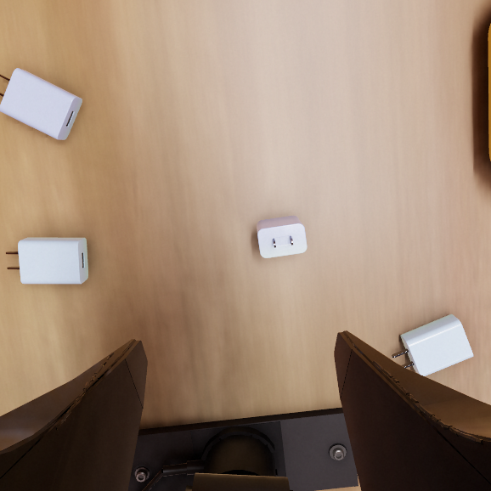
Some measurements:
The left/right gap between the gripper fingers and point <99, 47> measures 11 centimetres to the left.
Only counting the approach direction, point <265, 146> is forward of the fingertip plane by 27 centimetres.
For alignment with point <114, 211>, the direction of travel is left.
Compared with the jaws, point <265, 146> is off to the right.
To be level with point <99, 47>, the gripper must still advance 32 centimetres.
